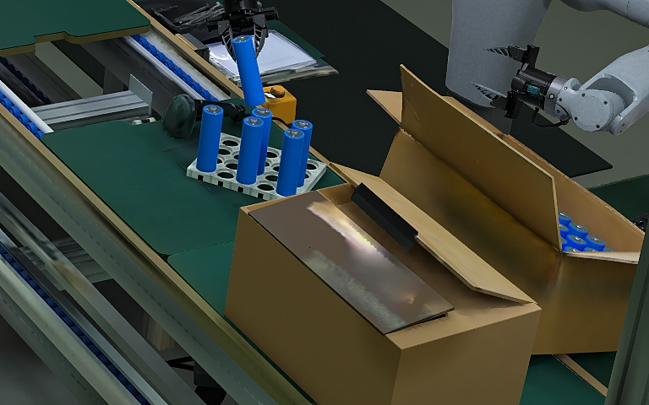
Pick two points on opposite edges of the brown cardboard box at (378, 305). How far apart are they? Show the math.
Real size ≈ 37.1 cm
Endpoints: (307, 394), (442, 227)
Size in pixels = √((442 - 307)² + (394 - 227)²) = 215 px
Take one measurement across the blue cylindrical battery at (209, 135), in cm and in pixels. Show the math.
Real size ≈ 13.8 cm
Endpoints: (205, 172), (213, 105)
Size in pixels = √((213 - 205)² + (172 - 105)²) = 67 px
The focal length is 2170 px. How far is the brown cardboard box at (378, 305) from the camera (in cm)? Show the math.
Distance = focal length × real size / size in pixels = 2170 × 37.1 / 215 = 374.5 cm
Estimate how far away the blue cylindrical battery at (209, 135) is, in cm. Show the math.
Distance = focal length × real size / size in pixels = 2170 × 13.8 / 67 = 447.0 cm
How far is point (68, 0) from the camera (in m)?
4.89
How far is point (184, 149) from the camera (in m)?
4.36
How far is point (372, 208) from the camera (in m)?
3.68
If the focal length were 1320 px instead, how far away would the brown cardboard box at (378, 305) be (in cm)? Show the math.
Distance = focal length × real size / size in pixels = 1320 × 37.1 / 215 = 227.8 cm
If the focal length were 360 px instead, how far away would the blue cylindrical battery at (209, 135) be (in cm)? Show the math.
Distance = focal length × real size / size in pixels = 360 × 13.8 / 67 = 74.1 cm
